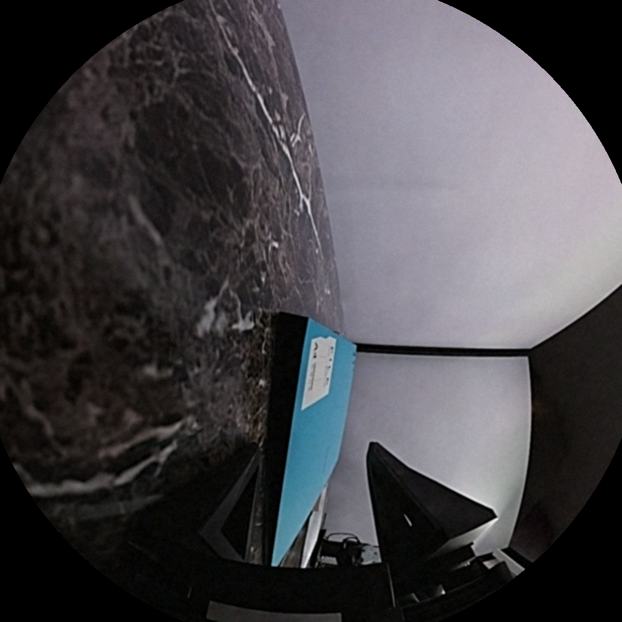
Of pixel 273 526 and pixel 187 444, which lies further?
pixel 273 526

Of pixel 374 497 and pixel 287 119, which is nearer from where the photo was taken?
pixel 374 497

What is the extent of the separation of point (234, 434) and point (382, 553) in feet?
0.31

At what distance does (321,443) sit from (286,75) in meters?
0.35

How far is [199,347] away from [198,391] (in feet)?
0.05

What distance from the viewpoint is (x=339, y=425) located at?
1.092ft

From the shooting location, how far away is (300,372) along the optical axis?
0.446ft

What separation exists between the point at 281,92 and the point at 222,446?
0.724ft

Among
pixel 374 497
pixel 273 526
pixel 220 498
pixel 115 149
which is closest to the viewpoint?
pixel 115 149

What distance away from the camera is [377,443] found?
10.3 centimetres

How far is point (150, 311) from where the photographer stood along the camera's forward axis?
0.05 metres

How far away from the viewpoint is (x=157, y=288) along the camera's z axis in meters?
0.06

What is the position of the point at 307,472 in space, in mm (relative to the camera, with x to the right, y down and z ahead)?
(-3, 149, 178)

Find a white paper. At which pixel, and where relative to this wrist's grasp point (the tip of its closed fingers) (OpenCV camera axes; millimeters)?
[311,539], offset (-2, 434, 230)

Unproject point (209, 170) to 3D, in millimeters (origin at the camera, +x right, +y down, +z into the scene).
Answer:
(-37, -52, 69)

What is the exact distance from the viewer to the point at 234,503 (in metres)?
0.06

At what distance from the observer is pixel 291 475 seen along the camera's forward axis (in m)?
0.14

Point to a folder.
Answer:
(293,444)

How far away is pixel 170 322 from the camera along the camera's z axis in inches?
2.40
